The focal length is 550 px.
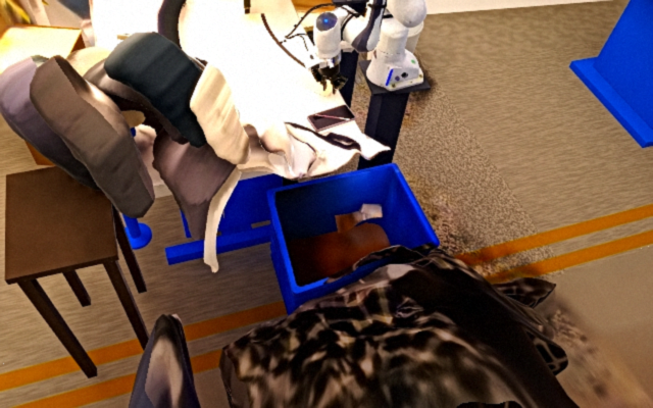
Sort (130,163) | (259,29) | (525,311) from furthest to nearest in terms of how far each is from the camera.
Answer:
(259,29)
(525,311)
(130,163)

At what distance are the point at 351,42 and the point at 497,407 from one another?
117.4 centimetres

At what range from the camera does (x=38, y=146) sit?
1.48 meters

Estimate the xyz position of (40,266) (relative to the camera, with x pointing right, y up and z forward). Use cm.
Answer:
(-79.5, -17.4, 151.6)

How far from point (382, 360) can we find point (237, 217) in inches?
46.33

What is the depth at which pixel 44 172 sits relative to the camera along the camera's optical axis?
171.6cm

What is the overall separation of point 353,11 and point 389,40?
227mm

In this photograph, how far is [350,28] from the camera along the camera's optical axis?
175.2 cm

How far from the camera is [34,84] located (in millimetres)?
1328

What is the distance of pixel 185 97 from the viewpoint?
1.43m

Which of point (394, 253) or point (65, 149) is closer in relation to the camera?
point (65, 149)

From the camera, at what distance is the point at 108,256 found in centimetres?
155.4

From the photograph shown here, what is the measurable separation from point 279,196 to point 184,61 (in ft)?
2.80

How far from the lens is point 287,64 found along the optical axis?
6.991 feet

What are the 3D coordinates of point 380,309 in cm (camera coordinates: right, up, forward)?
(17.4, -34.4, 177.8)

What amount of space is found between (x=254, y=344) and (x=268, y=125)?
0.69 meters

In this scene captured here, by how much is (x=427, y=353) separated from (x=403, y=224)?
85.2 cm

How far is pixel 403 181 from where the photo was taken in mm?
2247

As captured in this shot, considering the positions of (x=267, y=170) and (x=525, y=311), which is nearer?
(x=267, y=170)

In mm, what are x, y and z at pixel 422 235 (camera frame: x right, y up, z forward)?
(381, -123, 2157)

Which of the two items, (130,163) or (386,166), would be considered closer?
(130,163)

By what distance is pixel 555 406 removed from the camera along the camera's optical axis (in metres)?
1.61

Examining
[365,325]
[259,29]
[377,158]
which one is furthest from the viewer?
[377,158]
